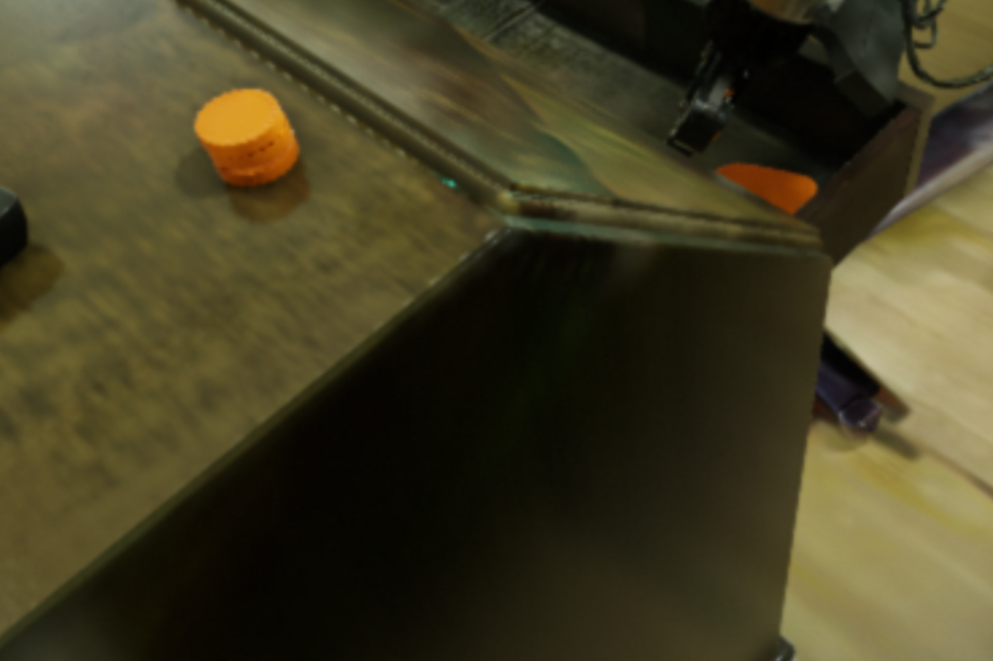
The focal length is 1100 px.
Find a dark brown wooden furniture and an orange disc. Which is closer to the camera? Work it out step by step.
Dark brown wooden furniture: pixel (327, 33), depth: about 54.5 cm
Orange disc: pixel (236, 125), depth: about 41.4 cm
Comparison: 41.4 < 54.5
Closer: orange disc
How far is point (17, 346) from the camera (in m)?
0.377
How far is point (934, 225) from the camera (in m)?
1.776
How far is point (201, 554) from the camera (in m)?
0.355
